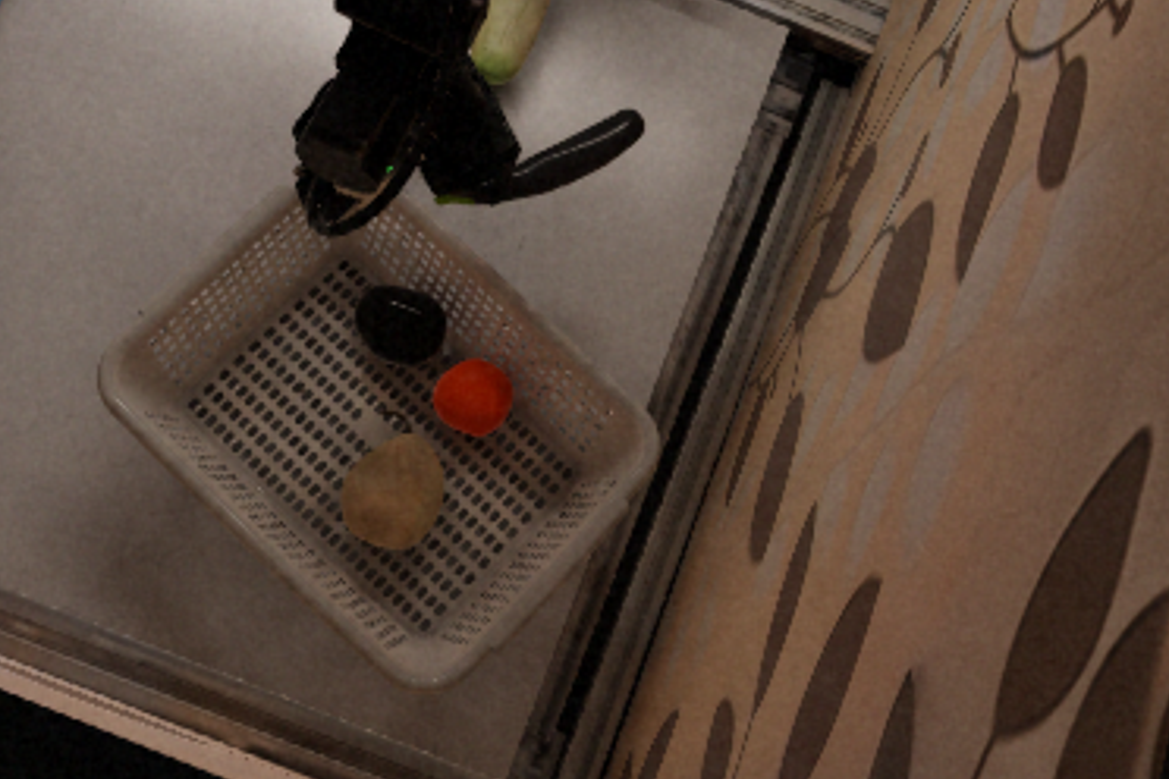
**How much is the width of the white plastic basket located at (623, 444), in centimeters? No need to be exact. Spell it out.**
Thirty-six centimetres.

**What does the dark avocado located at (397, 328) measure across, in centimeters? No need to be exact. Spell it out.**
Seven centimetres.

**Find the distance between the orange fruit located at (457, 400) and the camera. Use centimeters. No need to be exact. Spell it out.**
One hundred twenty-five centimetres.

